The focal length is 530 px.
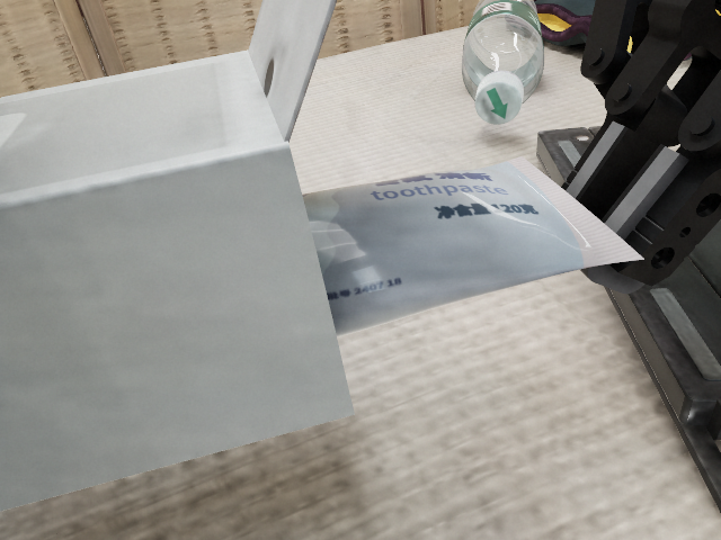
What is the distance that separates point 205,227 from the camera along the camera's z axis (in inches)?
3.57

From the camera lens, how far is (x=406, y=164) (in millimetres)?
359

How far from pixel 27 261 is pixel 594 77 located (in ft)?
0.498

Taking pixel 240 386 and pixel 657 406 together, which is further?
pixel 657 406

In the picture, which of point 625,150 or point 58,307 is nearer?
point 58,307

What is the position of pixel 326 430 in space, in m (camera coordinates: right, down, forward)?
(-0.012, 0.057, 0.189)

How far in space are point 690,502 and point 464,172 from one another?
0.370 feet

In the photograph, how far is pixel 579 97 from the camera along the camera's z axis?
1.384ft

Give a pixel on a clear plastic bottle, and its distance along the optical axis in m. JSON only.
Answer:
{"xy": [518, 28], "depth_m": 0.385}

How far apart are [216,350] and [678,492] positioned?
0.138 metres

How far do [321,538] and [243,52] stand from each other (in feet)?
0.457

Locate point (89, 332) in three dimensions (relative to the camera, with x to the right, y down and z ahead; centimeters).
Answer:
(-4.9, 1.1, 9.6)

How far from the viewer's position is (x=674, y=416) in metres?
0.170

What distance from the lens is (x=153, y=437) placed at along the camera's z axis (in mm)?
112

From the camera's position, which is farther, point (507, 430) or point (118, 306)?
point (507, 430)

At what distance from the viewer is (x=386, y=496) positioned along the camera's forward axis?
0.540 ft

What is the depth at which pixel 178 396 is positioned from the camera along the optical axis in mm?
108

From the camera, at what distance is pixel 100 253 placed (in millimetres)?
89
